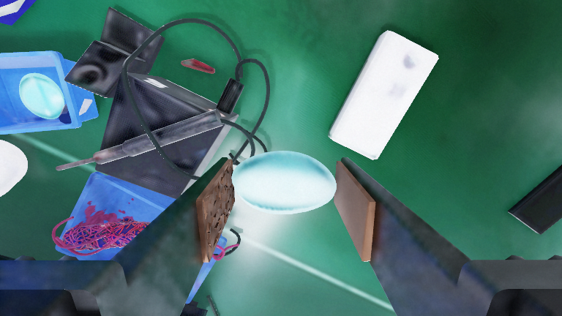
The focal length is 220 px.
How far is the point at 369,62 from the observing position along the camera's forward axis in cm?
28.0

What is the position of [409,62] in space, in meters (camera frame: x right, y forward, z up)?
(0.160, 0.274, 0.119)

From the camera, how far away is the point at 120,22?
0.898 ft

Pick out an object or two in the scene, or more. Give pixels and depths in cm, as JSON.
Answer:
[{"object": "black flat slab", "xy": [548, 211], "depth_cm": 35.7}, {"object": "soldering iron", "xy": [191, 126], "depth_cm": 22.4}]

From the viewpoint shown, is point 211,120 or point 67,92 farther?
point 67,92

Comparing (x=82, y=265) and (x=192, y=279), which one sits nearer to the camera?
(x=82, y=265)

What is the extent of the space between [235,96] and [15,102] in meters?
0.32

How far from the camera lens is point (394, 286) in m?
0.06

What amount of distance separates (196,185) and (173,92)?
0.683ft

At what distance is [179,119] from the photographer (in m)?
0.24

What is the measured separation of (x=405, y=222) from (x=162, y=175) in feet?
0.86

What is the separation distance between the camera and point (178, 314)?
2.38 inches

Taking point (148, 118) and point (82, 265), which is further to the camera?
point (148, 118)

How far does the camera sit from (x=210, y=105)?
27.8 centimetres

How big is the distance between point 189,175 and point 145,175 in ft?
0.18

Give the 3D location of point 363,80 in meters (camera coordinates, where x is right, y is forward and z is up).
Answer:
(0.105, 0.282, 0.100)

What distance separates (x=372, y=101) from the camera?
0.943 ft

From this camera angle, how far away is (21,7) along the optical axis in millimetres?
272
